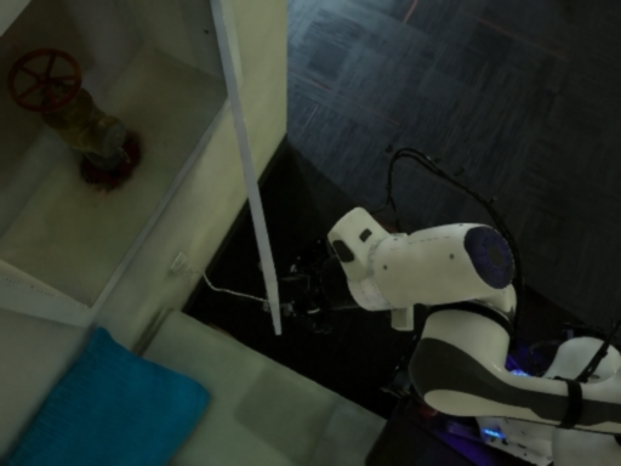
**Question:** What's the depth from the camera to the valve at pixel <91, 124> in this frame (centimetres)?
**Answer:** 102cm

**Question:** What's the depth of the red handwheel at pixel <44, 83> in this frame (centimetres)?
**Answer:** 90cm

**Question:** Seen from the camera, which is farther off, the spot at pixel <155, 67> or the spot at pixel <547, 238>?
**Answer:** The spot at pixel <547, 238>

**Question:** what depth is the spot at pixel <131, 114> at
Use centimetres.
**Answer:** 128cm

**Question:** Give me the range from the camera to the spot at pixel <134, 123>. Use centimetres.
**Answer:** 127cm

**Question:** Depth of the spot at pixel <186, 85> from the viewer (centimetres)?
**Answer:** 131cm

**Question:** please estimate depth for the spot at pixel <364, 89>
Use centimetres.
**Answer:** 235cm

